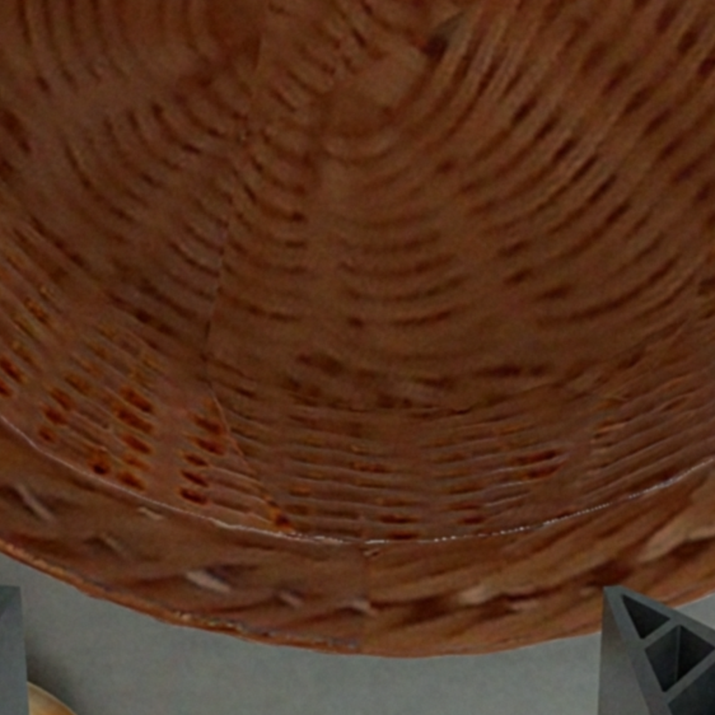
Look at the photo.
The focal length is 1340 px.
Given 60cm, is the spot at pixel <288, 92> nearer the camera than that? True or false?
Answer: True.
Camera distance of the spot at pixel <336, 501> in centimetres?
Answer: 22.7cm.
Using depth, how far is the spot at pixel <222, 15> from the spot at pixel <336, 501> in centimetres?
Answer: 9.1cm.
Where along the depth axis is the spot at pixel <172, 182>, counting from the camera in centimetres?
Answer: 25.3cm.
Estimate the distance from the camera to the spot at pixel <222, 15>. (in centimetres)
Answer: 24.6cm.
What's the distance to the spot at pixel <491, 330> from the camera position in centimetres?
Answer: 24.8cm.
Estimate the true distance between the spot at pixel <288, 92> and the spot at pixel <28, 130>. (in centimetres)
Answer: 5.0cm.
